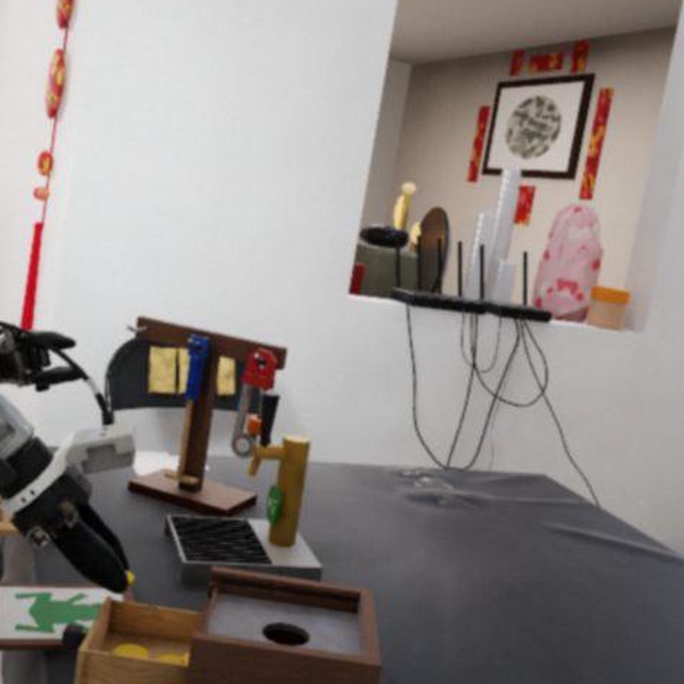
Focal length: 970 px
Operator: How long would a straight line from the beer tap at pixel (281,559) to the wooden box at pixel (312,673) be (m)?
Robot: 0.35 metres
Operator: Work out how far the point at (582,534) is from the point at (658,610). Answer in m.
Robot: 0.25 metres
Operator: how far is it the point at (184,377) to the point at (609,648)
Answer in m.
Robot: 1.64 metres
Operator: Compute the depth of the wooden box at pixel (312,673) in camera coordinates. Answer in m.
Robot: 0.73 metres
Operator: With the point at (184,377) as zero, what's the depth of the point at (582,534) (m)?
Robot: -1.10 metres
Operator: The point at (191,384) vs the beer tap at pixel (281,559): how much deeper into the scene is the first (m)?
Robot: 0.17 metres
